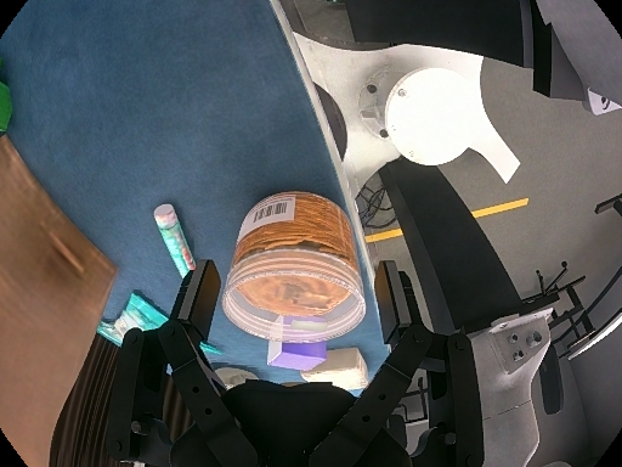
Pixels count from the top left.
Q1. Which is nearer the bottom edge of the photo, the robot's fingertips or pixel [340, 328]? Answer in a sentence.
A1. Pixel [340, 328] is closer to the bottom edge than the robot's fingertips.

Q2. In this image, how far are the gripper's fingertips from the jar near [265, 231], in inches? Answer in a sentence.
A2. From the end effector fingertips to the jar near [265, 231] it is 0.9 inches.

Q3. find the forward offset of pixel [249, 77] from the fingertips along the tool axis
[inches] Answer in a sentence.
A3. Projected onto the approach axis, the distance from the fingertips to pixel [249, 77] comes to 2.0 inches.

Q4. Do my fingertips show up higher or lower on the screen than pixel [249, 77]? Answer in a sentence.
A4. In the image, the fingertips appear lower than pixel [249, 77].

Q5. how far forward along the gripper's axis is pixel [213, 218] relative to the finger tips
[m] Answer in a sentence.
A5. In the pointing direction, the distance still to close between the jaws and pixel [213, 218] is 0.051 metres.

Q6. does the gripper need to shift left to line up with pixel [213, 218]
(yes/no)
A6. yes

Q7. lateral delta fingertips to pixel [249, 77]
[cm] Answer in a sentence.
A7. The sideways correction needed to align the end effector with pixel [249, 77] is 2.4 centimetres to the left.

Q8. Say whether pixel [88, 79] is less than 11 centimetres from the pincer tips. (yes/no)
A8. no

